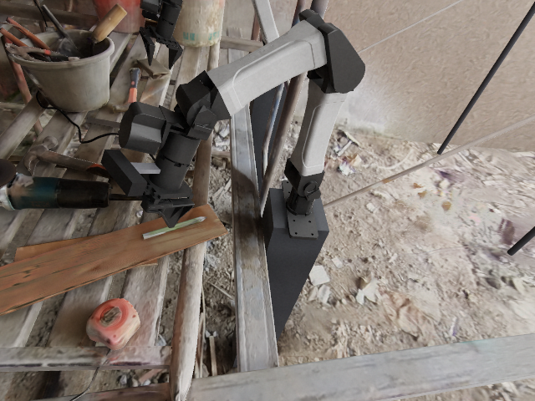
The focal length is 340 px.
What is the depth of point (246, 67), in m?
0.512
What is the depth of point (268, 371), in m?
0.587
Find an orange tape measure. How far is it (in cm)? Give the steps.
Pixel: (108, 323)
Edge pixels: (97, 306), (128, 340)
Size in the image = sqrt((128 - 97)**2 + (340 - 306)**2) = 46 px
Real size ~ 7.6 cm
Depth = focal length * real size / size in the image = 340 * 7.6 / 46 = 56.2 cm
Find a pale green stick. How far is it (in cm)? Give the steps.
Pixel: (155, 233)
Edge pixels: (143, 236), (207, 216)
Size in the image = sqrt((207 - 143)**2 + (236 - 216)**2) = 67 px
Real size ~ 14.2 cm
Depth = focal length * real size / size in the image = 340 * 14.2 / 67 = 72.1 cm
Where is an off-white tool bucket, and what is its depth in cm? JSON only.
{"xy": [89, 75], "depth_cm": 91.3}
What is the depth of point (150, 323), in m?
0.584
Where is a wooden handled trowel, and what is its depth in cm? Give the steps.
Pixel: (119, 12)
Edge pixels: (90, 46), (121, 6)
Size in the image = sqrt((121 - 90)**2 + (46 - 6)**2) = 51 px
Real size ~ 14.4 cm
Depth = focal length * real size / size in the image = 340 * 14.4 / 51 = 96.0 cm
